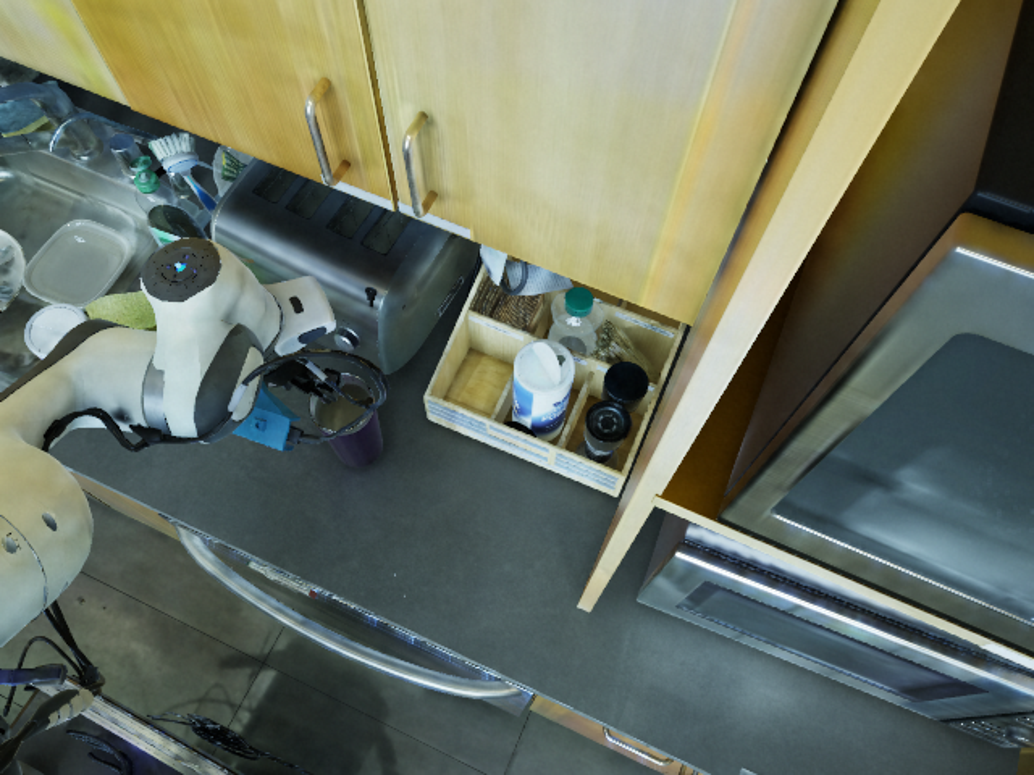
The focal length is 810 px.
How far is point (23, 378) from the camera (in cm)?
67.6
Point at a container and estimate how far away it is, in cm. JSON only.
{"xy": [634, 381], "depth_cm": 105.1}
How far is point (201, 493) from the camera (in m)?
1.138
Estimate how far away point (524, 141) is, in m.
0.614
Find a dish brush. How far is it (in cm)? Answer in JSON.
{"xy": [186, 157], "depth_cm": 110.0}
